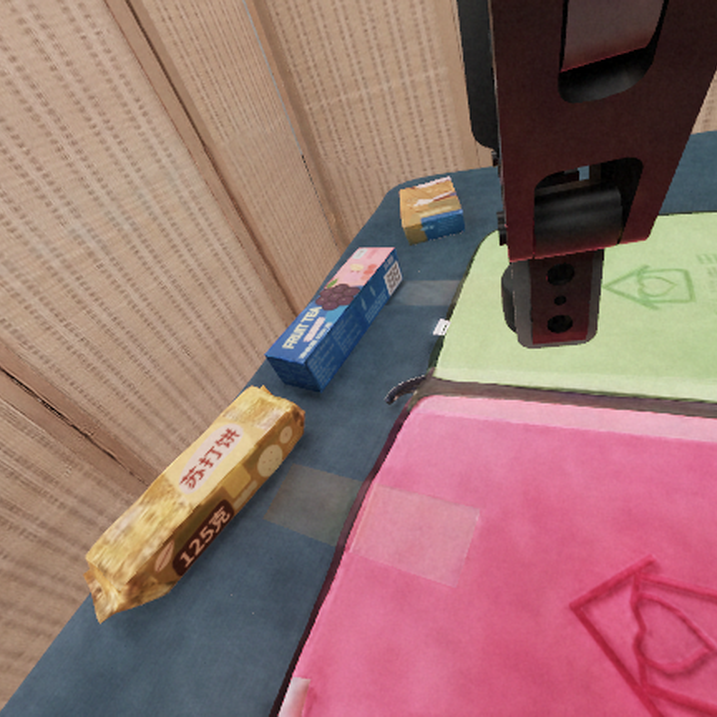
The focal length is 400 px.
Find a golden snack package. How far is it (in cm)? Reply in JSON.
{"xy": [115, 563], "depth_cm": 27.3}
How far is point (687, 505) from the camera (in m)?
0.237
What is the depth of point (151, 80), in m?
0.657
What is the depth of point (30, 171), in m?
0.591
